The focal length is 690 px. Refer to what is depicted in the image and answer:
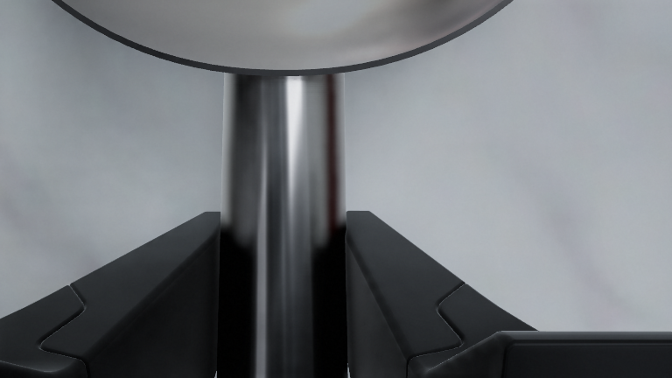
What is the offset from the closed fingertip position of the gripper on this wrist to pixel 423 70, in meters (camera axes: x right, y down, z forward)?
(0.030, -0.037, 0.055)

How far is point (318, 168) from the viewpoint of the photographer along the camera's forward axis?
0.298 feet

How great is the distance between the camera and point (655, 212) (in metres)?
0.182

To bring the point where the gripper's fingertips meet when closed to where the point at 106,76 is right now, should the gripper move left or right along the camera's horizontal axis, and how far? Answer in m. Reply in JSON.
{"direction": "left", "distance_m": 0.043}

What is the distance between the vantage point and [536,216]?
0.179 metres

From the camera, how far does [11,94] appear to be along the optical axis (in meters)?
0.157

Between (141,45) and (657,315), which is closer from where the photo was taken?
(141,45)

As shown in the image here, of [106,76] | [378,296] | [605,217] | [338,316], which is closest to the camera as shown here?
[378,296]

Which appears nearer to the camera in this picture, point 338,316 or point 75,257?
point 338,316

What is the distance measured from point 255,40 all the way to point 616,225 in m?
0.116

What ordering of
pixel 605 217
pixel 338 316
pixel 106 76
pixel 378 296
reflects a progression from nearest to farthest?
pixel 378 296 → pixel 338 316 → pixel 106 76 → pixel 605 217

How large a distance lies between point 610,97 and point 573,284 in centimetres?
5.0

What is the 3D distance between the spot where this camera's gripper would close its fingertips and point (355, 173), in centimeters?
6.2

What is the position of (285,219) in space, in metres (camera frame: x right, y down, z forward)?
(-0.007, 0.004, 0.089)

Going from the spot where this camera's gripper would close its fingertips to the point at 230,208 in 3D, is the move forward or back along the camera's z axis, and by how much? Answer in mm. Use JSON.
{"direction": "back", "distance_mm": 19}

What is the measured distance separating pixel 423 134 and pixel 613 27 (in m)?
0.053

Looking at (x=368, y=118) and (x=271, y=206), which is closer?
(x=271, y=206)

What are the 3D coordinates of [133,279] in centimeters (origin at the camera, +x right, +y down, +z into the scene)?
(-2.3, 1.0, 7.7)

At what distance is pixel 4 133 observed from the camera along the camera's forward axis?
15.8cm

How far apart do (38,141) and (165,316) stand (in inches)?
3.94

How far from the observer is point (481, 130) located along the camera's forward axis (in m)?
0.171

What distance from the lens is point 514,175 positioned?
0.175 meters

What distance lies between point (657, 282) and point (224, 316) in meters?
0.139

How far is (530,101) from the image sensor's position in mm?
171

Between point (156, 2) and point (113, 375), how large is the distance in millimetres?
70

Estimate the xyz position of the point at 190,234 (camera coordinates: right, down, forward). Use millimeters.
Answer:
(-20, 6, 94)

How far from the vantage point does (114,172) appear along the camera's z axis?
0.163 metres
